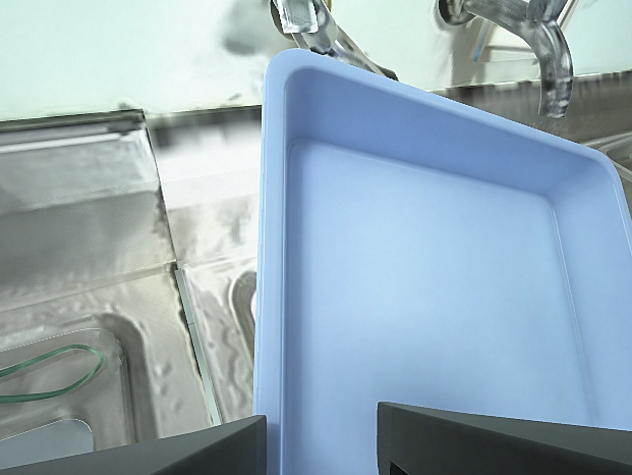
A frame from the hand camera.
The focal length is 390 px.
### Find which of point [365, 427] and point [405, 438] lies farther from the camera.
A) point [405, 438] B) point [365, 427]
B

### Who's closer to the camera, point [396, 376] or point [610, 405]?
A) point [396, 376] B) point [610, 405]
A

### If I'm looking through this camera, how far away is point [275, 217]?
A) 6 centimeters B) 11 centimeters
B

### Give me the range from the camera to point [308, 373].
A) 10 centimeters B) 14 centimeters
B

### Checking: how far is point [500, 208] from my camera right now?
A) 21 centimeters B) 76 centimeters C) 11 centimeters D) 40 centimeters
A

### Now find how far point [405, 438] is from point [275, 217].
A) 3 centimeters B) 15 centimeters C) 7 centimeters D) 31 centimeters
C

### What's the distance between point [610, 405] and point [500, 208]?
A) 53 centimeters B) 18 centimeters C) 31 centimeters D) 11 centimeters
D

